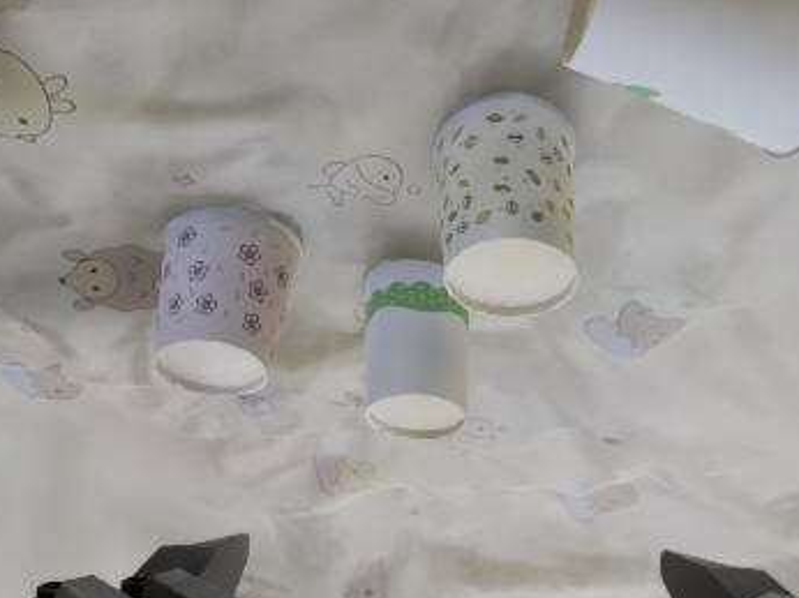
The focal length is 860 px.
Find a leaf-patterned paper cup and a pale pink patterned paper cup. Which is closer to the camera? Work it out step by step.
Leaf-patterned paper cup: pixel (513, 271), depth ≈ 34.4 cm
Pale pink patterned paper cup: pixel (229, 296), depth ≈ 39.6 cm
Comparison: 34.4 < 39.6
Answer: leaf-patterned paper cup
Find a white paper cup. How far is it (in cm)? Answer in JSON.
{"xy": [680, 17], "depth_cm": 25.6}
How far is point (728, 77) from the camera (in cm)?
26.3
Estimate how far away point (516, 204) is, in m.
0.325
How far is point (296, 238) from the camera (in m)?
0.434
